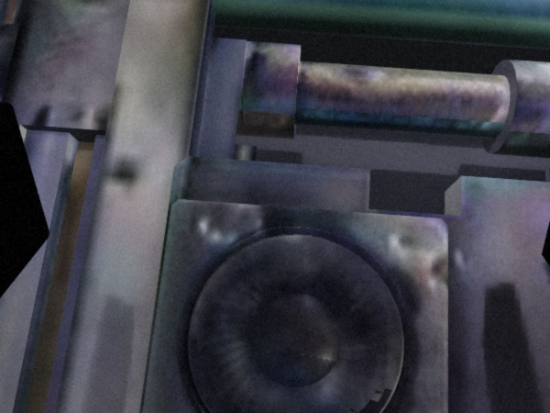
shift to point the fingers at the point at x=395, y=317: Right 21 mm / down 38 mm
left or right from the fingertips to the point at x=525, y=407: Right
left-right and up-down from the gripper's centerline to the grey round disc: Left 8 mm / down 39 mm
